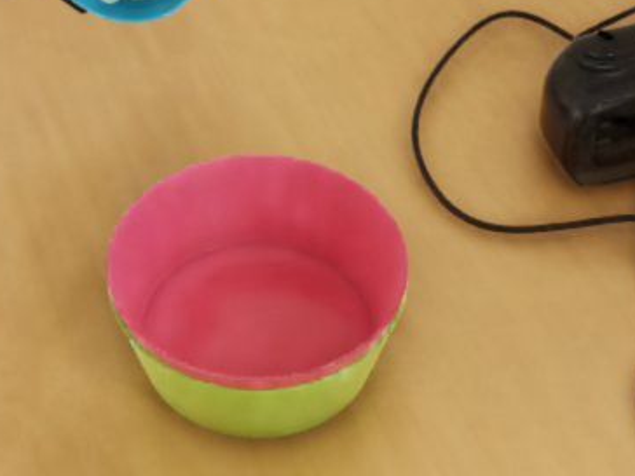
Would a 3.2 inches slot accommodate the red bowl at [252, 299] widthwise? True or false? False.
